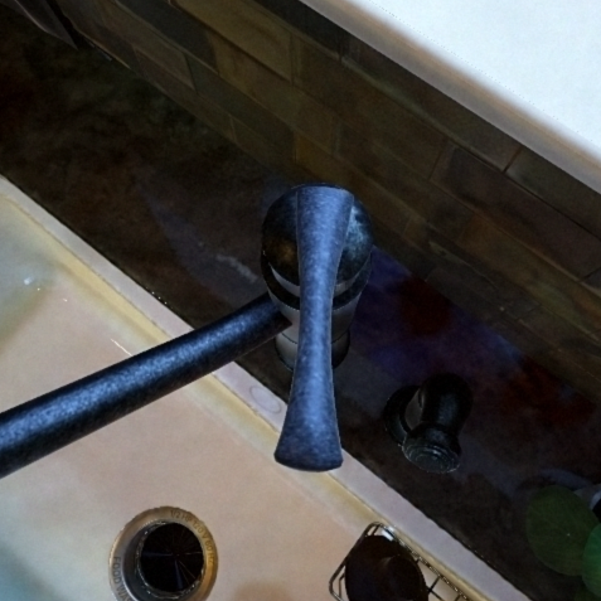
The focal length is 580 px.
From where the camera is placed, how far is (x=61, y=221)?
47.8 cm

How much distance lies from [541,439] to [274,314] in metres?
0.257

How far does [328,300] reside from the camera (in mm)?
175

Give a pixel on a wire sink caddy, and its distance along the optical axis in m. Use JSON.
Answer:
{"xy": [342, 565], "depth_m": 0.480}

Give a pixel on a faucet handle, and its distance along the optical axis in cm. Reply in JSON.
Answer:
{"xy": [321, 228], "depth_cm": 19.4}

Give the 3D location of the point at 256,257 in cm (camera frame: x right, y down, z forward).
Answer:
(-3.5, -3.5, 46.8)

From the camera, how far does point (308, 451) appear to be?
0.146 meters

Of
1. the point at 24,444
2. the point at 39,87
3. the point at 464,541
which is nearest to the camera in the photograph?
the point at 24,444

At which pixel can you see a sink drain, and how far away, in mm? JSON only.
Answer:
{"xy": [164, 566], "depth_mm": 672}

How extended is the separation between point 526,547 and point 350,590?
0.500 ft

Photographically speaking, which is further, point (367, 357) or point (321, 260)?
point (367, 357)

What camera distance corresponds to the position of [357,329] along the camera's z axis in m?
0.453

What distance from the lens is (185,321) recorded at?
1.498 feet

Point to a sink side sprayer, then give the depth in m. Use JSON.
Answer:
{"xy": [445, 407], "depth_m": 0.317}

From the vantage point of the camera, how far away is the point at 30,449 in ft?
0.681

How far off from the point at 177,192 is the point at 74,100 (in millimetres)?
128

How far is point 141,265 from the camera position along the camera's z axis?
0.467 m

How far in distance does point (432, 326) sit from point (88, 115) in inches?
13.40

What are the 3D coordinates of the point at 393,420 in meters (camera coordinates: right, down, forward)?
(0.067, 0.086, 0.424)

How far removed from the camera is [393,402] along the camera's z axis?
42.9 cm

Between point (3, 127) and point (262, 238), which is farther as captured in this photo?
point (3, 127)
